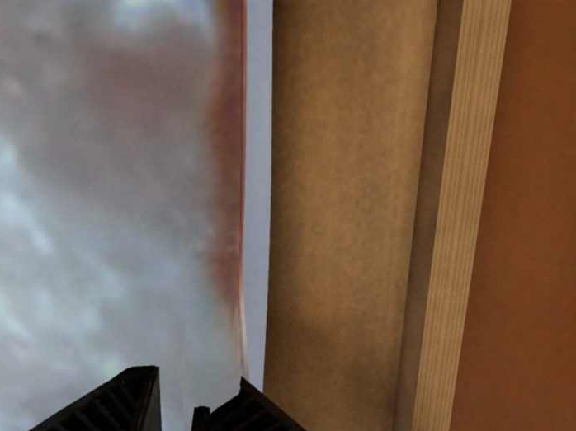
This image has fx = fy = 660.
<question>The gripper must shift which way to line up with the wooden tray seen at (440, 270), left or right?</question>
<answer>From what I can see, right.</answer>
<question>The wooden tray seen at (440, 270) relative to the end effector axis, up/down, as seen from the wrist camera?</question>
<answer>Move 2.1 cm up.</answer>
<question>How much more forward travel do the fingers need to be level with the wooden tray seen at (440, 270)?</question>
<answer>That'd be 2.0 cm.</answer>
